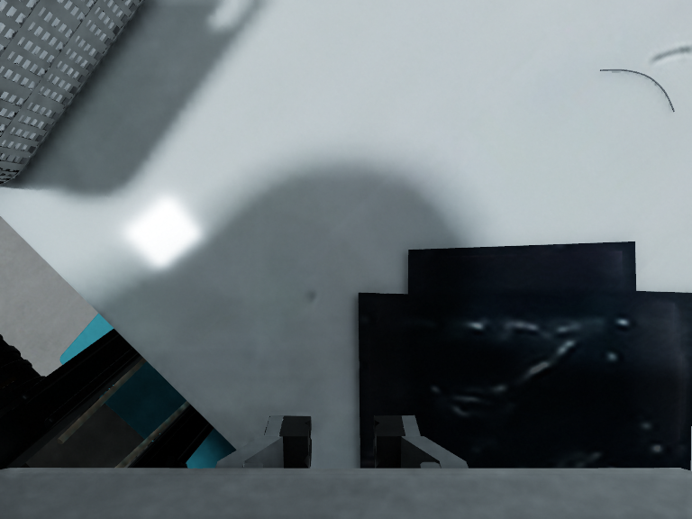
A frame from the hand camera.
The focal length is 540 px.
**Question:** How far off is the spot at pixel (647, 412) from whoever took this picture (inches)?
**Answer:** Roughly 9.6 in.

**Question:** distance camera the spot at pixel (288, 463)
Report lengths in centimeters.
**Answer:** It's roughly 17.6 cm from the lens.

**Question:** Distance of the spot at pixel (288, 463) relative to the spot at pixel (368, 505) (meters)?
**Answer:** 0.057 m or so.

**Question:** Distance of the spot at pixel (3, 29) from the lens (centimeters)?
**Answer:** 16.4 cm or so.

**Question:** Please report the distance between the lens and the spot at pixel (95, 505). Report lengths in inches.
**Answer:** Looks like 4.9 in.

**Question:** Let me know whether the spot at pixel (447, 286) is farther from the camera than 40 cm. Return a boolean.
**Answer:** false

